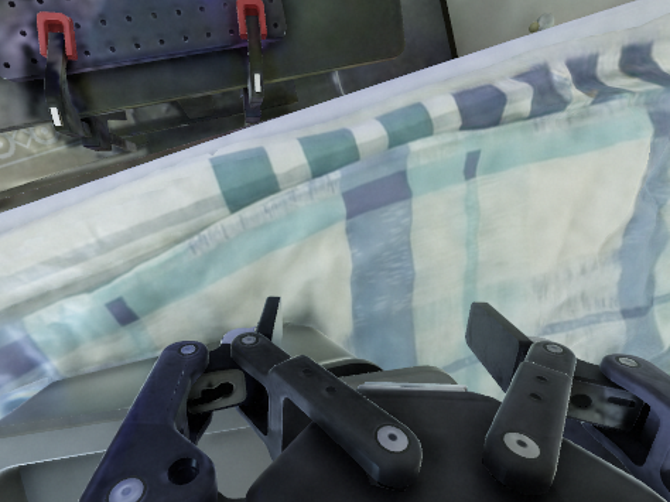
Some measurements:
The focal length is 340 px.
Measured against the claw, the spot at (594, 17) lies right.
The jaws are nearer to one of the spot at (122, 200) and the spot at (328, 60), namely the spot at (122, 200).
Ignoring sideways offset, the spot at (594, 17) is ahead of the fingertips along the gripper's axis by two hundred twenty-nine millimetres.
